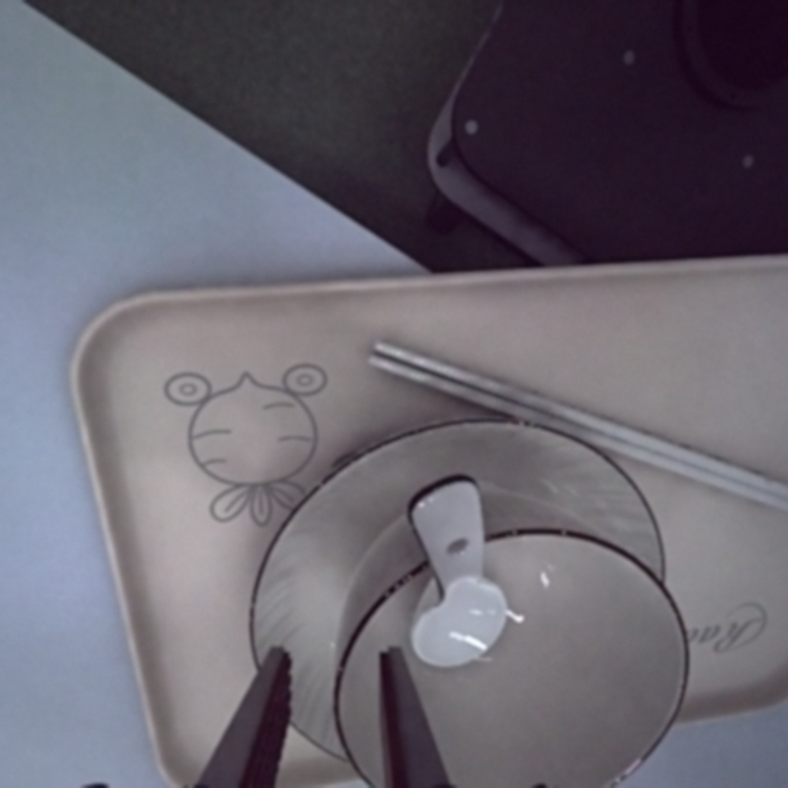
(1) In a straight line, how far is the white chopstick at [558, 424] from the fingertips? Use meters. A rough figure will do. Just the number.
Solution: 0.14
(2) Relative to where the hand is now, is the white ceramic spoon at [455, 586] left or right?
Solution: right
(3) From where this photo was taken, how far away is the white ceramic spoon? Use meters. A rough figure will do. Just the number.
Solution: 0.16
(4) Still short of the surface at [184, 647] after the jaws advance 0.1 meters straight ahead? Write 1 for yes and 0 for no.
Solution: 0
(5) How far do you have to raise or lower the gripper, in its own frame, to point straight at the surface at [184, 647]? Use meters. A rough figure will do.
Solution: down: 0.03
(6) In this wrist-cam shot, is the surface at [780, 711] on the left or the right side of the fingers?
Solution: right
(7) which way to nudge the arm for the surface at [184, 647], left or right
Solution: left
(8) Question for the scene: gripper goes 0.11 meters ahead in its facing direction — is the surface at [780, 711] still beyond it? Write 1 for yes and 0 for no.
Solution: 1
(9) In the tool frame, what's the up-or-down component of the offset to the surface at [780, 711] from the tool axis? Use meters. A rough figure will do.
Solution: down: 0.10
